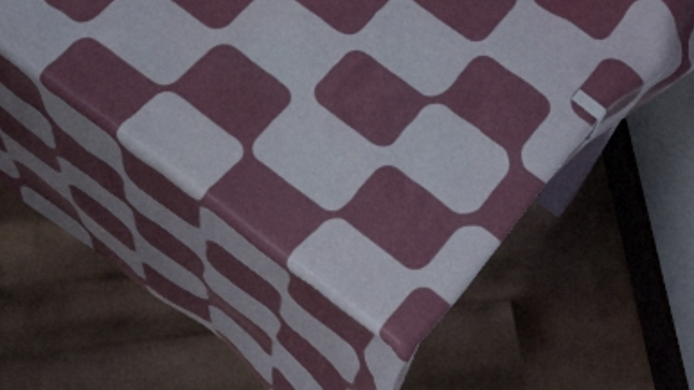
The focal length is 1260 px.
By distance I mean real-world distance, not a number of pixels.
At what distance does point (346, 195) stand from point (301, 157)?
0.05m

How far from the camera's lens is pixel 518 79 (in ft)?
3.63

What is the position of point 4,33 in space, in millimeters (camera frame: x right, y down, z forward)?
(-287, -137, 1089)

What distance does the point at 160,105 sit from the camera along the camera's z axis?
1.07 m

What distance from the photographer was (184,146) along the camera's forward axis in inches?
41.79

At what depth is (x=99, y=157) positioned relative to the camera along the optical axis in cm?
114.2

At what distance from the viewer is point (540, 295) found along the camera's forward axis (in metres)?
1.86

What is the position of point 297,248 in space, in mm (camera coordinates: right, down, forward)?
(-39, 43, 1033)

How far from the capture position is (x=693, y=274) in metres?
1.66

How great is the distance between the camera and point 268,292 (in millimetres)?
1124

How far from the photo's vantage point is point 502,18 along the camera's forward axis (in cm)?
113.1

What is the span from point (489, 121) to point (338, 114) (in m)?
0.13

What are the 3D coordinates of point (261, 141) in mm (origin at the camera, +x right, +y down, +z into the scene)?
(-71, -45, 1069)

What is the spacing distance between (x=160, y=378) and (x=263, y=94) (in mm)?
786

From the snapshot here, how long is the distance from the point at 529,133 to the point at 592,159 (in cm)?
64.9

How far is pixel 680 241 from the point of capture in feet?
5.56
